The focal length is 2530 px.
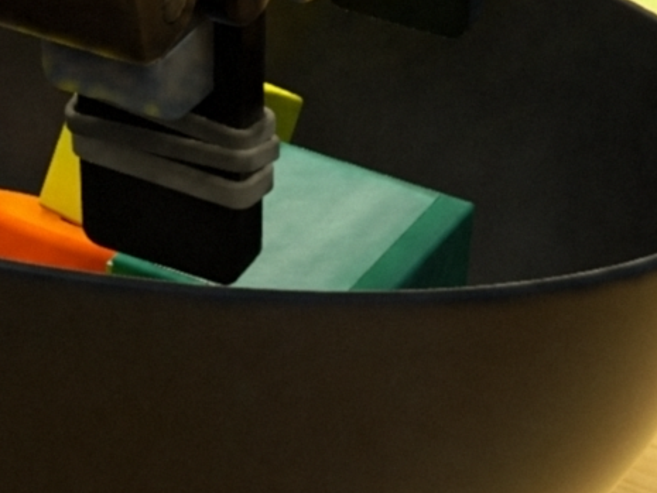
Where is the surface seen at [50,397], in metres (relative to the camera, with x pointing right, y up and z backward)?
(-0.028, -0.015, -0.255)

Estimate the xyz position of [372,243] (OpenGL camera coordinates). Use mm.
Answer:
(6, 0, -356)

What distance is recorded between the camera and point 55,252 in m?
0.363

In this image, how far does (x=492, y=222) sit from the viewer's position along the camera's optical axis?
39.0 centimetres

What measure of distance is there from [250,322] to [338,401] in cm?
1.5

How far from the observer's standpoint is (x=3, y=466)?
260 millimetres

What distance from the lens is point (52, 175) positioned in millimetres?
380

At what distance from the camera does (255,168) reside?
29.5 cm

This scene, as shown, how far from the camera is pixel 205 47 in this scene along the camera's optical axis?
28.6 cm

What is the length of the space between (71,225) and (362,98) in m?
0.056

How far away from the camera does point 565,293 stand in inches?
10.47

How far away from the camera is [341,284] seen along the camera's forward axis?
0.347 meters

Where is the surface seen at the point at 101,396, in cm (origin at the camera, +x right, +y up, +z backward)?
(-2.3, -1.5, -25.4)

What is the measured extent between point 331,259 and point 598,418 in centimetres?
7.5

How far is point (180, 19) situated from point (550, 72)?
130 millimetres

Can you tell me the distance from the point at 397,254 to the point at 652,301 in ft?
0.264

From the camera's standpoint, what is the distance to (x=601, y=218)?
373mm
